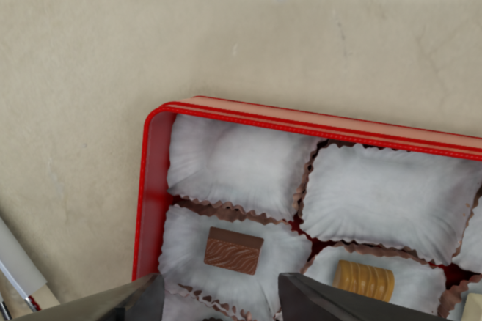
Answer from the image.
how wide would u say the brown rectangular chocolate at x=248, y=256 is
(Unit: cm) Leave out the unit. 2.4
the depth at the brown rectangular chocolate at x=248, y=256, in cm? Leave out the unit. 21.4
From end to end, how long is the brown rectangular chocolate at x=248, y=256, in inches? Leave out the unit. 1.3
